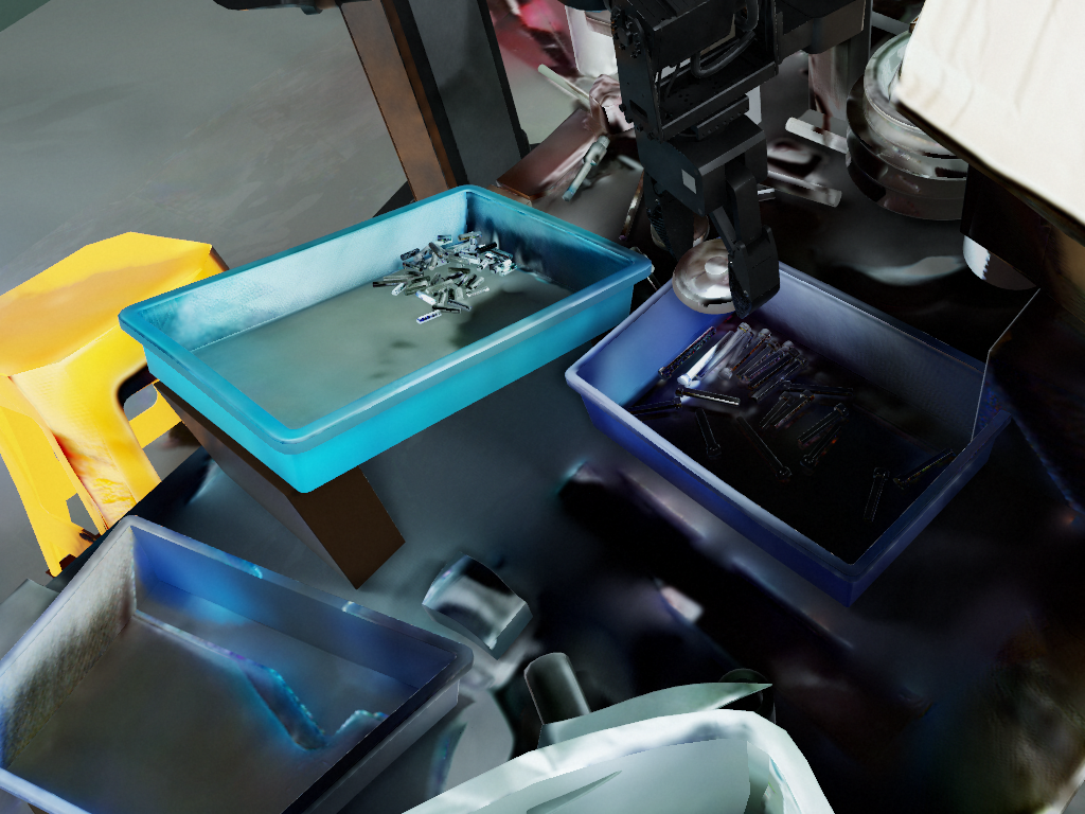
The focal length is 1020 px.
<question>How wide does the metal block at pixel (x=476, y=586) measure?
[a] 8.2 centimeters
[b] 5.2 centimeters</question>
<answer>b</answer>
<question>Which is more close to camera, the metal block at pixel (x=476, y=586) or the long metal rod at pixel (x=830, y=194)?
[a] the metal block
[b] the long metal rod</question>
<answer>a</answer>
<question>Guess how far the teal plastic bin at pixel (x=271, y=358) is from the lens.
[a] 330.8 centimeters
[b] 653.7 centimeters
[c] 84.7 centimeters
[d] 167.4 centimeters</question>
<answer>c</answer>
